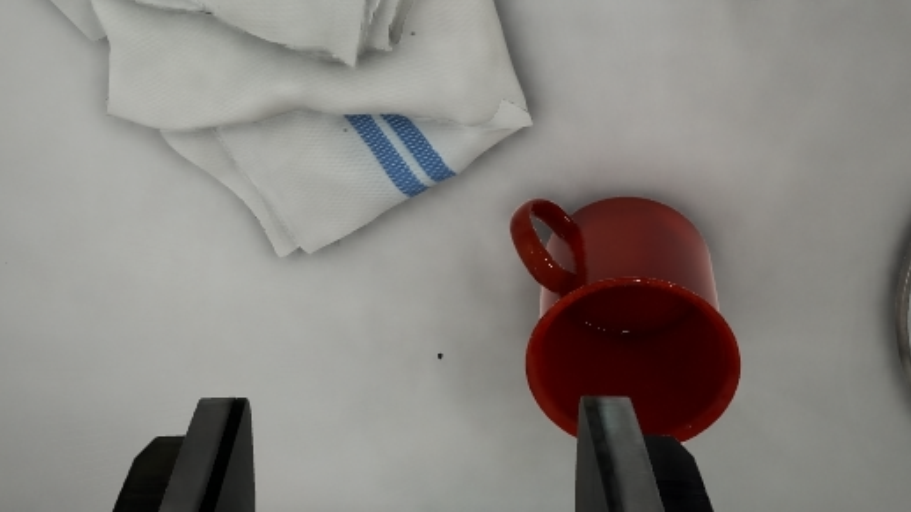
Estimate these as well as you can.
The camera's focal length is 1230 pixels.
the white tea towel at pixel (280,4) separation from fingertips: 36.0 centimetres.
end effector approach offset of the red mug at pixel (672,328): 38.5 centimetres.
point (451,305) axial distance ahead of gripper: 40.3 centimetres.
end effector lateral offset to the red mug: Right by 11.5 centimetres.
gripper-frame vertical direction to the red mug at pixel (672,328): Down.
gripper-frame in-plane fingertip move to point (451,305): Right by 0.8 centimetres / down by 17.3 centimetres.
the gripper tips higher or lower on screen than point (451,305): Lower.
